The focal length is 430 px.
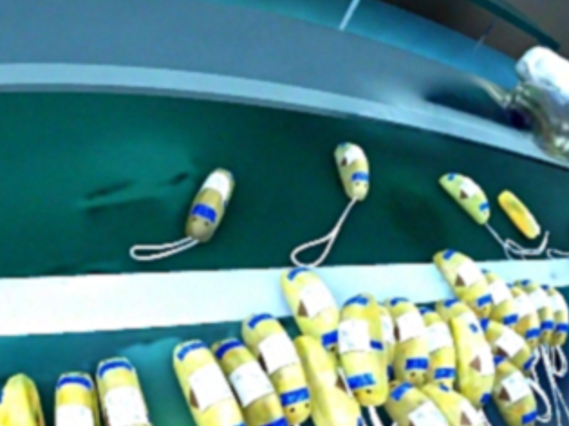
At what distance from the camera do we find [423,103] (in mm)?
760

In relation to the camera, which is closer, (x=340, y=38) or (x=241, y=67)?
(x=241, y=67)

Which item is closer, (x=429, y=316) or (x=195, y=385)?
(x=195, y=385)

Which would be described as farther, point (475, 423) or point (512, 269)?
point (512, 269)

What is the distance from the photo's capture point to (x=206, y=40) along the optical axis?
0.65 m

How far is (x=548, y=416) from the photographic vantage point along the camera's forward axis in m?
0.35

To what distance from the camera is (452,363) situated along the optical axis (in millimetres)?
325

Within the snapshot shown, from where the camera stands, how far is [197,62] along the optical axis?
588 mm

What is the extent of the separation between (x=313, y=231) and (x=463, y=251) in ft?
0.68

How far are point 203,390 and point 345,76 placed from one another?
601mm

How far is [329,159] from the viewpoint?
540mm

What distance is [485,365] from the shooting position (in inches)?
12.63

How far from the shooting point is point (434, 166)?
2.054 ft

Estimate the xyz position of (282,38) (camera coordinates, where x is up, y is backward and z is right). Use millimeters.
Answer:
(320, -742, -12)

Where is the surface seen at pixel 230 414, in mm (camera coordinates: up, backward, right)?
(-123, -244, -37)

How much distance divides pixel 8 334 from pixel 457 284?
422 millimetres

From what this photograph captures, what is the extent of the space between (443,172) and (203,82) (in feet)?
1.24
